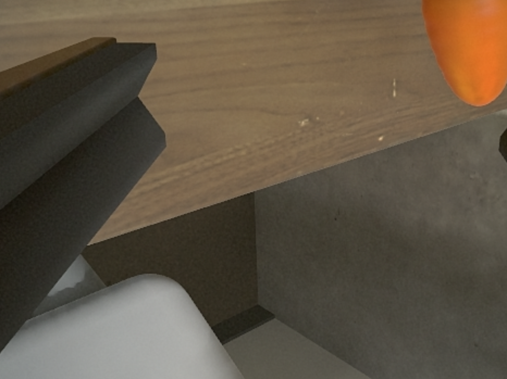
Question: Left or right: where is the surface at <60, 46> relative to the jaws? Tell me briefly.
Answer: My answer: left.

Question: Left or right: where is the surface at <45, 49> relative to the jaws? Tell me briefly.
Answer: My answer: left.

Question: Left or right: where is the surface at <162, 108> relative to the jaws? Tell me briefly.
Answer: My answer: left.

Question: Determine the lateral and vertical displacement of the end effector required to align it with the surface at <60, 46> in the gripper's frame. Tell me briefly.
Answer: It's 0.122m left and 0.018m down.

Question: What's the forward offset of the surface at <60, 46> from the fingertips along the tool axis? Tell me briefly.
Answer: Roughly 0.157m ahead of the tips.

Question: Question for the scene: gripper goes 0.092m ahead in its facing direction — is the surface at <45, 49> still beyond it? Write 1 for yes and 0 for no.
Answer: 1

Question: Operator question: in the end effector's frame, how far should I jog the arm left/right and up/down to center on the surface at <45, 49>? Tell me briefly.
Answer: Shift 0.127m left and 0.019m down.

